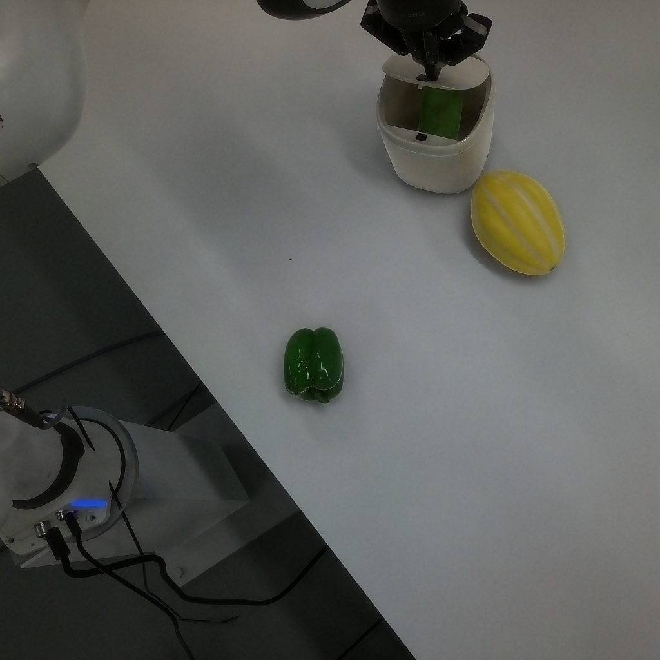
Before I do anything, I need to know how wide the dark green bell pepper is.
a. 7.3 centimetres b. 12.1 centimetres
a. 7.3 centimetres
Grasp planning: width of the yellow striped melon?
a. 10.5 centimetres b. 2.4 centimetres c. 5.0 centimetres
a. 10.5 centimetres
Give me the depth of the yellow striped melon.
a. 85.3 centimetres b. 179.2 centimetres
a. 85.3 centimetres
